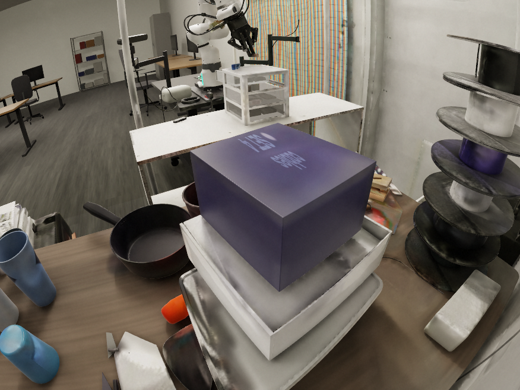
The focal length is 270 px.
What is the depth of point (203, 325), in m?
0.302
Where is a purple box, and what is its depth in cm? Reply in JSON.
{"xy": [278, 210], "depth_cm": 22.4}
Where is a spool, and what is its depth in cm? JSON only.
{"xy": [431, 222], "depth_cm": 42.4}
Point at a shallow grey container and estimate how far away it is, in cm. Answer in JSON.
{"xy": [226, 344], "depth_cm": 27.8}
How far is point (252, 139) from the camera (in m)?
0.359
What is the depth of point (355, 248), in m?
0.335
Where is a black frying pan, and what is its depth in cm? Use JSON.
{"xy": [155, 254], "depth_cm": 49.8}
